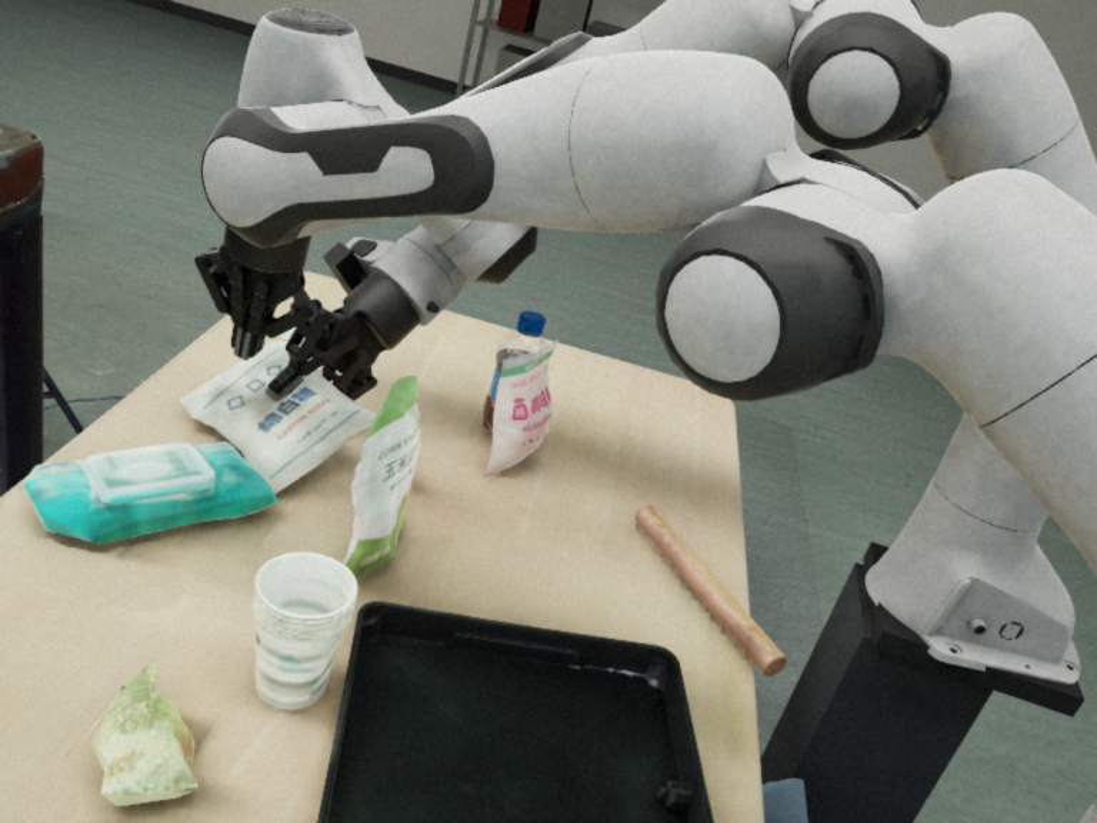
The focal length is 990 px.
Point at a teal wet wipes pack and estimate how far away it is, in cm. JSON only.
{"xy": [223, 482], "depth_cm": 90.7}
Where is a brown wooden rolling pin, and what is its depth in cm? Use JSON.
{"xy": [692, 575], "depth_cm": 99.8}
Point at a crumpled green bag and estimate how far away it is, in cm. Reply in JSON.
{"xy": [137, 759], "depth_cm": 63.1}
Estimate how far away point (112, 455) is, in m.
0.881
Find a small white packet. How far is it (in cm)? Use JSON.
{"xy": [519, 430], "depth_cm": 108.1}
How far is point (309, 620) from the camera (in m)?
0.696
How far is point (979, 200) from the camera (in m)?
0.476
